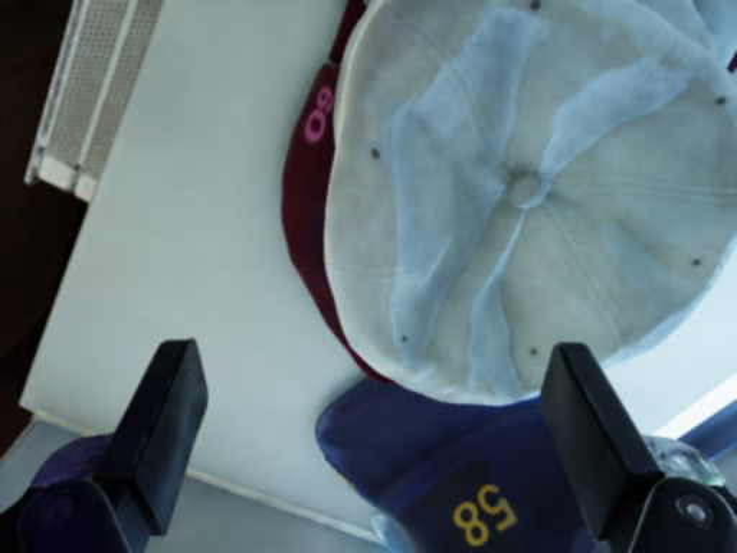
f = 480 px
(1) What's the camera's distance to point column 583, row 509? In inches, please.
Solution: 3.9 inches
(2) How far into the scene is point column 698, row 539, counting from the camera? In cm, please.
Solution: 7.1 centimetres
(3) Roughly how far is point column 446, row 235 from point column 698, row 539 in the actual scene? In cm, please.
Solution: 12.7 centimetres
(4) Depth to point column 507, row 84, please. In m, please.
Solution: 0.167 metres
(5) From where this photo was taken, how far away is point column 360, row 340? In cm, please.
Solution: 20.8 centimetres
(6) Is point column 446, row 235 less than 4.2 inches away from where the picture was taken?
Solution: no
